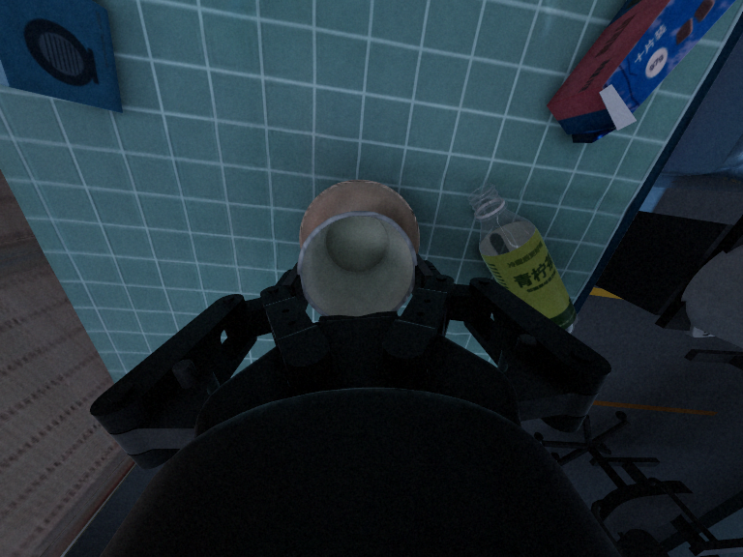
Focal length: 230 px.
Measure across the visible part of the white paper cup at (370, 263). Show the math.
True size ≈ 6.7 cm
Edges: (298, 263), (416, 263)
Apparent size = 416 - 298 = 118 px
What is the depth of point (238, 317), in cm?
10.2
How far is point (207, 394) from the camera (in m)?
0.068
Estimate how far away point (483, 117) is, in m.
0.230
